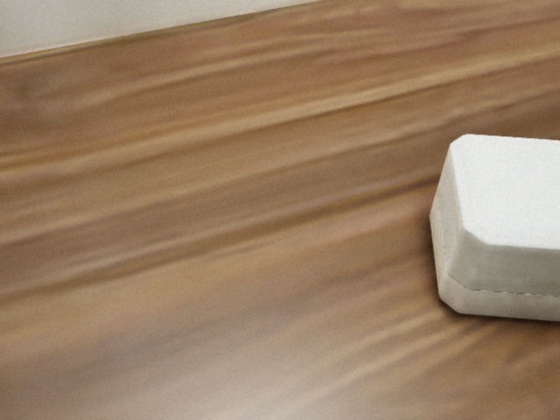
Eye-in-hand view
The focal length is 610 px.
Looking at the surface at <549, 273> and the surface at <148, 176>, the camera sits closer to the surface at <549, 273>.
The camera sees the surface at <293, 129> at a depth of twenty-eight centimetres.
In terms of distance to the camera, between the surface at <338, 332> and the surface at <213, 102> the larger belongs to the surface at <213, 102>.
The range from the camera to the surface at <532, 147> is twenty-one centimetres.
